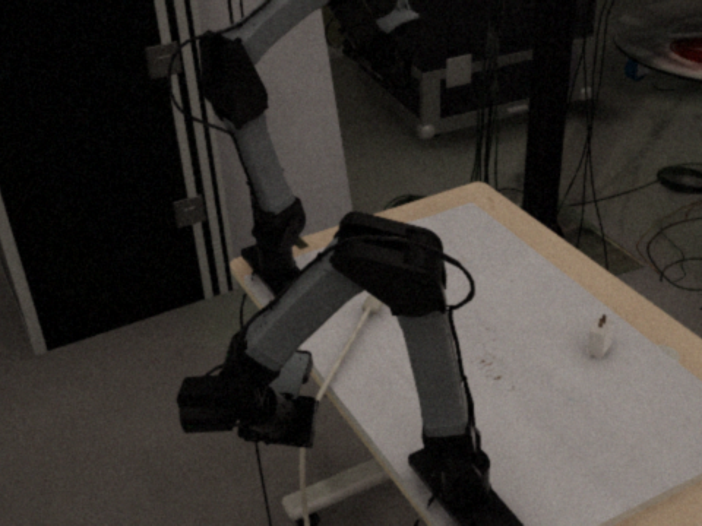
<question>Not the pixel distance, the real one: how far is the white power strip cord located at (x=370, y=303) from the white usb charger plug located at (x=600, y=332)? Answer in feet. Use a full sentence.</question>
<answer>The distance of the white power strip cord located at (x=370, y=303) from the white usb charger plug located at (x=600, y=332) is about 1.3 feet.</answer>
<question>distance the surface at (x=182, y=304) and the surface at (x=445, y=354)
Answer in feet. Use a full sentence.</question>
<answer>The distance of the surface at (x=182, y=304) from the surface at (x=445, y=354) is about 6.0 feet.</answer>
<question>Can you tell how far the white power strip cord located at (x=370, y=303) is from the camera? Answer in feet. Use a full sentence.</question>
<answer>The image puts the white power strip cord located at (x=370, y=303) at a depth of 5.4 feet.</answer>
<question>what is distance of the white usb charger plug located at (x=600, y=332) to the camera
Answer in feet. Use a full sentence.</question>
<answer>In camera coordinates, the white usb charger plug located at (x=600, y=332) has a depth of 4.9 feet.</answer>
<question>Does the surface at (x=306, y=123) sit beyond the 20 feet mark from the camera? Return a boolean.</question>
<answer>false</answer>
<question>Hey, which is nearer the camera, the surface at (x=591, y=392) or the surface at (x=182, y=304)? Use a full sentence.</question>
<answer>Of the surface at (x=591, y=392) and the surface at (x=182, y=304), nearest the camera position is the surface at (x=591, y=392).</answer>
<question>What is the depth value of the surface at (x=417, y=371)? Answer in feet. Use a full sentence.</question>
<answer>The surface at (x=417, y=371) has a depth from the camera of 3.7 feet.</answer>
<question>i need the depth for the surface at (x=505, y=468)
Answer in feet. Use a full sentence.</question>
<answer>The distance between the lens and the surface at (x=505, y=468) is 4.4 feet.</answer>
